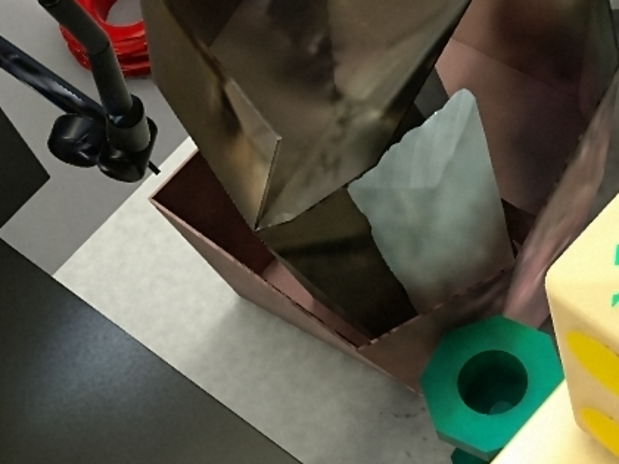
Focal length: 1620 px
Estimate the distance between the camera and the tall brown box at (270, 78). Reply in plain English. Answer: The tall brown box at (270, 78) sits 129 cm from the camera.
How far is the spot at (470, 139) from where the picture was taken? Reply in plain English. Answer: The image puts the spot at (470, 139) at a depth of 141 cm.
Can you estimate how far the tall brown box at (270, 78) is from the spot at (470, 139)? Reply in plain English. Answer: The vector from the spot at (470, 139) to the tall brown box at (270, 78) has a length of 21 cm.
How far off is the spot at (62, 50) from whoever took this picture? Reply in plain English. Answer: The distance between the lens and the spot at (62, 50) is 205 cm.
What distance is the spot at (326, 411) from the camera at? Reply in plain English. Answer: From the lens, the spot at (326, 411) is about 173 cm away.
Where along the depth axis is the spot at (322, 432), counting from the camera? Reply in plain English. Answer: The estimated depth of the spot at (322, 432) from the camera is 172 cm.
